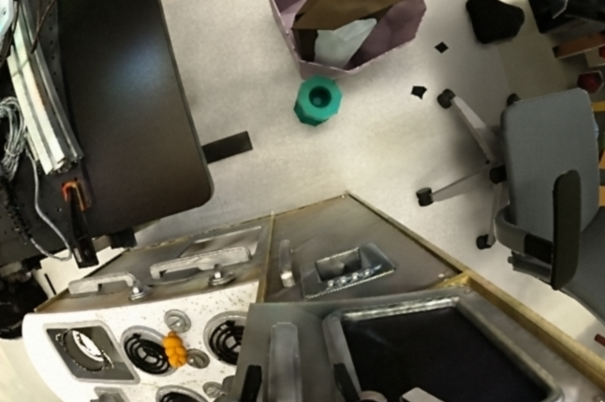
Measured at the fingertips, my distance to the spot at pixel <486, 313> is 8.1 inches.
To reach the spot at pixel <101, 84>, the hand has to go left.
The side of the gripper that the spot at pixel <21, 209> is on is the left.
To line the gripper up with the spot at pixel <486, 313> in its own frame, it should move 7.3 inches right and 0.7 inches down.
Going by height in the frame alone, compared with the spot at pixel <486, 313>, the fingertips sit lower.
